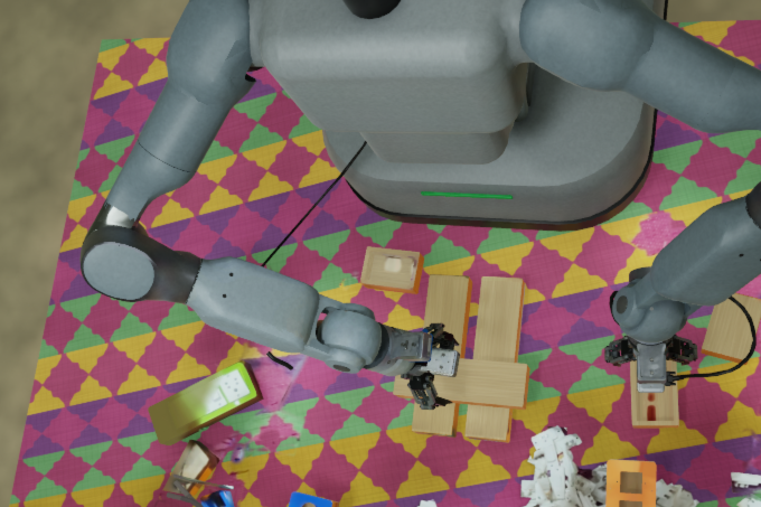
1. Let me know whether the lime green box at (244, 392) exceeds 13cm in width.
No
2. How far off is the long wooden box at (509, 291) from the lime green box at (244, 392), in centimetres?
55
3. Camera distance of the long wooden box at (509, 291), in centimetres?
175
